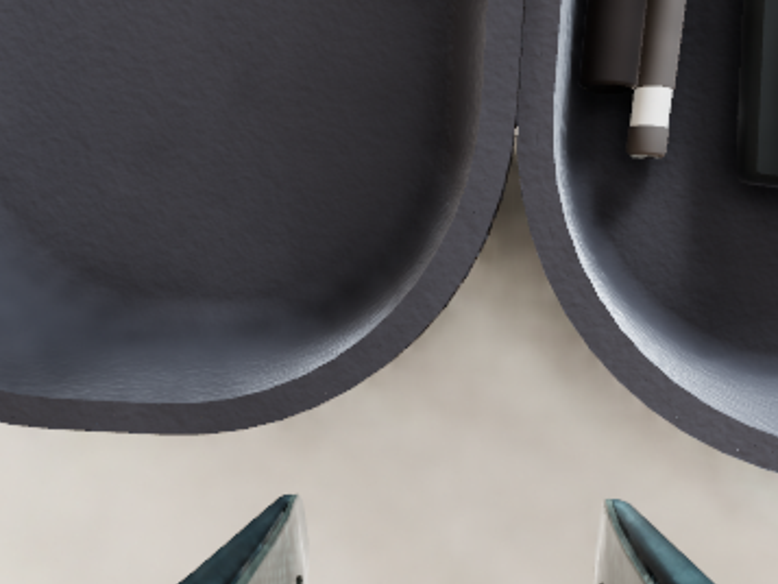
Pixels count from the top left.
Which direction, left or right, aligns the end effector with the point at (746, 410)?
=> right
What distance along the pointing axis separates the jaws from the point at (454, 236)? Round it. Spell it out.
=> two inches
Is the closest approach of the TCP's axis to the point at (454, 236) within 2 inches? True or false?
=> true
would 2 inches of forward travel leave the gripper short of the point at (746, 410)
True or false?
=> false
